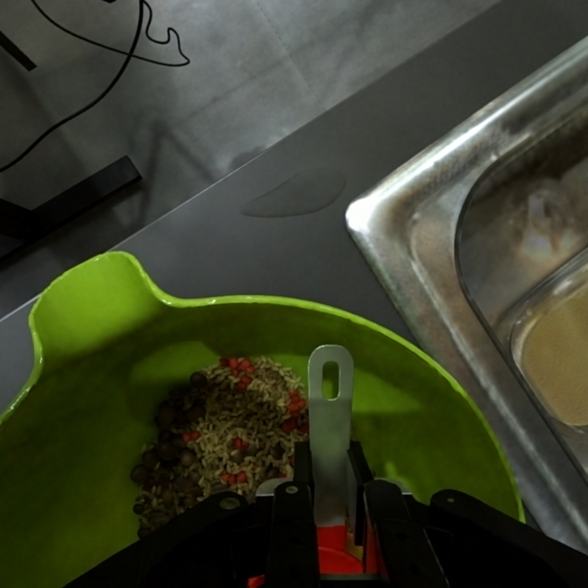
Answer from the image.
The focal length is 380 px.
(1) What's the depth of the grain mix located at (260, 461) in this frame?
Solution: 195 millimeters
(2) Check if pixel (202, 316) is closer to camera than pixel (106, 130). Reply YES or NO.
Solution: YES
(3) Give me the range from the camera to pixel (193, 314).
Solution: 144 millimeters
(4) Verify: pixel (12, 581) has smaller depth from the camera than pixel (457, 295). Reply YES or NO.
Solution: YES
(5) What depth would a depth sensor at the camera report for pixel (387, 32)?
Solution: 1107 millimeters
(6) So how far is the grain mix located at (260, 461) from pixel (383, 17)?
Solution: 1284 millimeters
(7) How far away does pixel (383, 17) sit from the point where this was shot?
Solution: 1107 millimeters
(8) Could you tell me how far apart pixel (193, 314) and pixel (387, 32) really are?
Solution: 1253 millimeters
